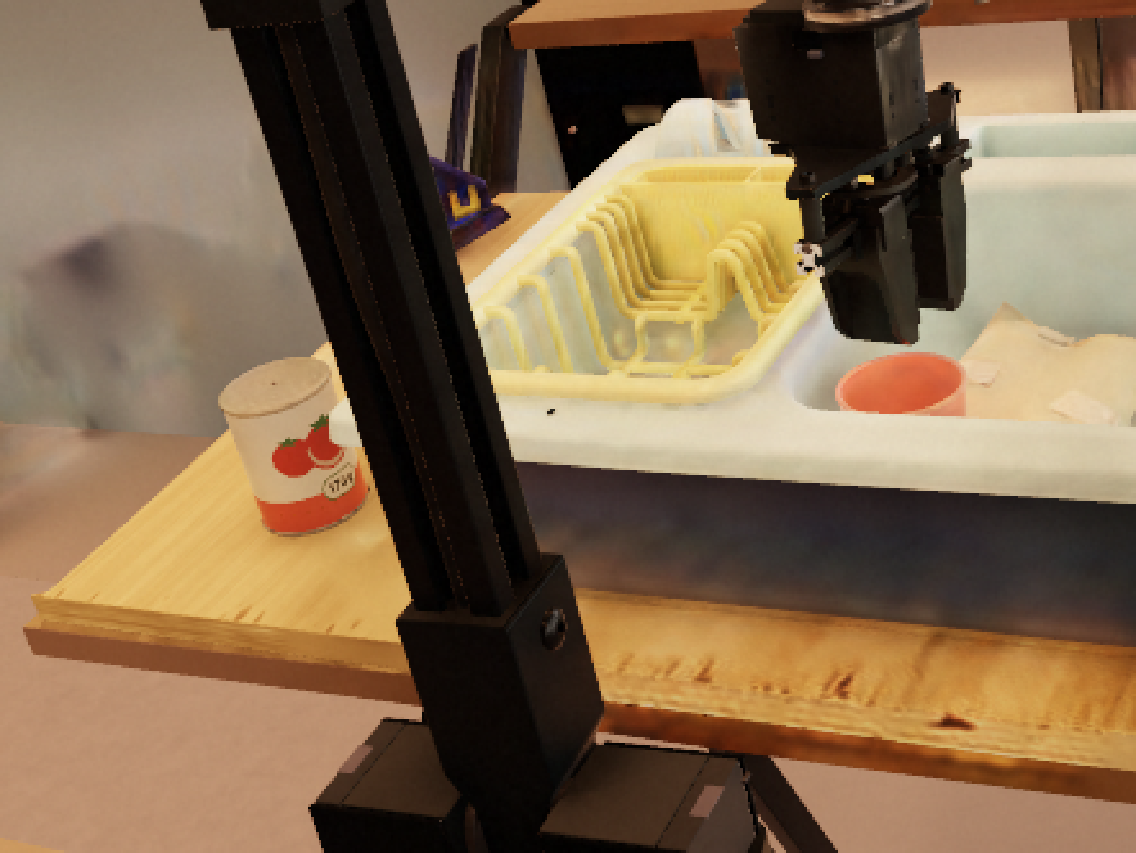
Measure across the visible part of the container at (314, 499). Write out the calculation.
Actual size ~ 7.1 cm
Opposite edges: (266, 365), (326, 529)
Apparent size = sqrt((326 - 266)**2 + (529 - 365)**2) = 175 px
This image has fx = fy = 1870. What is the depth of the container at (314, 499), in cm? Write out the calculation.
Distance from the camera = focal length * actual size / apparent size = 1870 * 7.1 / 175 = 75.9 cm
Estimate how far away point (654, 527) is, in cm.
63.1
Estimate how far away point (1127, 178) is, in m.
0.689
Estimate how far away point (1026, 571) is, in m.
0.572
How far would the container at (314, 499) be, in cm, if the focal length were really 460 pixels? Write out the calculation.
Distance from the camera = focal length * actual size / apparent size = 460 * 7.1 / 175 = 18.7 cm
